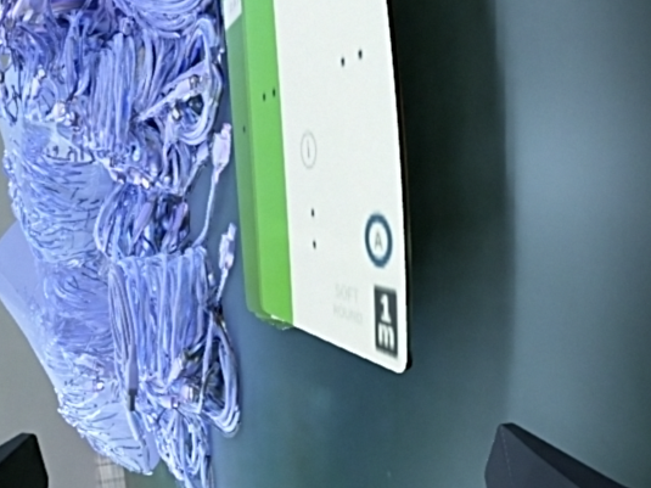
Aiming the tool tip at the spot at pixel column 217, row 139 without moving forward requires 2.8cm left and 0.3cm up.
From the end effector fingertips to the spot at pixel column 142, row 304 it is 28.2cm.
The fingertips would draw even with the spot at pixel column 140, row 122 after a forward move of 31.0cm.
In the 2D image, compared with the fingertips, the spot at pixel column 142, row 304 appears higher.
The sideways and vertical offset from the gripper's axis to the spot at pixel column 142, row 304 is 7.9cm left and 10.7cm down.
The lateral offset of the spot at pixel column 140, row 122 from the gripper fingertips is 8.6cm left.
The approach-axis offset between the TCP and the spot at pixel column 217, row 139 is 24.3cm.
